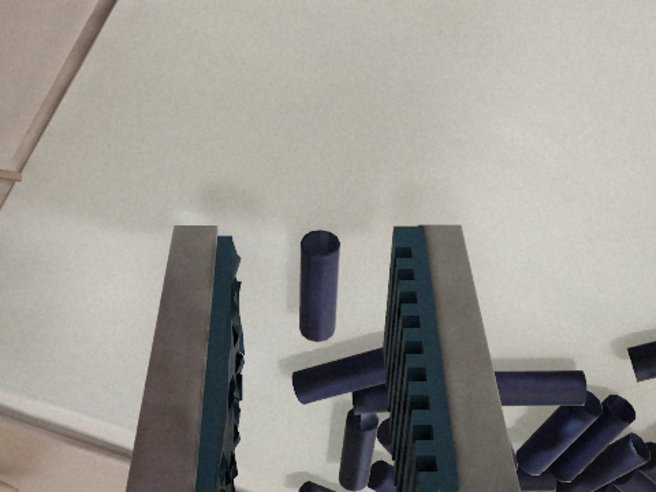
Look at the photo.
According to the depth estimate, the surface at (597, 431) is 19 cm from the camera.
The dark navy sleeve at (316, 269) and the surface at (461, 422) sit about 5 cm from each other.
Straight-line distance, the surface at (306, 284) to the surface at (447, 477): 6 cm.
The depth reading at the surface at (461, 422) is 11 cm.
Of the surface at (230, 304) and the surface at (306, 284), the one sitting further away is the surface at (306, 284).
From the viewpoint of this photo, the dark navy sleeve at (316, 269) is 16 cm away.
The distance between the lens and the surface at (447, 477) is 10 cm.
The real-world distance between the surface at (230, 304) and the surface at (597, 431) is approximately 9 cm.
